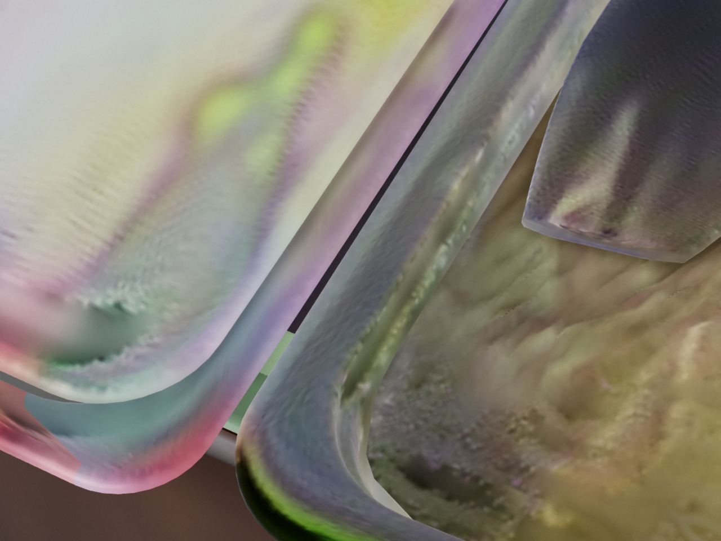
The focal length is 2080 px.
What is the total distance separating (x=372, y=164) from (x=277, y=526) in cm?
10.4

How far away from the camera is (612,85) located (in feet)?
1.765

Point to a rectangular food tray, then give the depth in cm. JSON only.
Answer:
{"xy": [45, 424], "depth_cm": 48.1}

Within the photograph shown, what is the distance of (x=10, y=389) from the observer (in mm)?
487

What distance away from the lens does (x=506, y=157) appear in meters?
0.536

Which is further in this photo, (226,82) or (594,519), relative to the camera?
(226,82)

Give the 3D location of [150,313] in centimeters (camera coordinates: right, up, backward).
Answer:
(-5.0, -1.0, -49.1)

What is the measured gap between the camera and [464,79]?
0.537 m

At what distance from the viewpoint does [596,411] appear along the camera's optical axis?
19.09 inches

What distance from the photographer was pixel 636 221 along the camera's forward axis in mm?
508

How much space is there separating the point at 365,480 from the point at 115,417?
6.2cm

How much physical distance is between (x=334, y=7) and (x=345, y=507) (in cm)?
14.5

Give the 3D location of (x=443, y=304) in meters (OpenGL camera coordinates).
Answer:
(0.020, -0.008, -0.513)

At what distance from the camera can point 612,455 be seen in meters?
0.475

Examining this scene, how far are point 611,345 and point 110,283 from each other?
0.119 meters

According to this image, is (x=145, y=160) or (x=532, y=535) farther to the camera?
(x=145, y=160)

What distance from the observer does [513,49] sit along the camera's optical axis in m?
0.542

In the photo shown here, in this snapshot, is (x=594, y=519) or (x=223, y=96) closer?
(x=594, y=519)
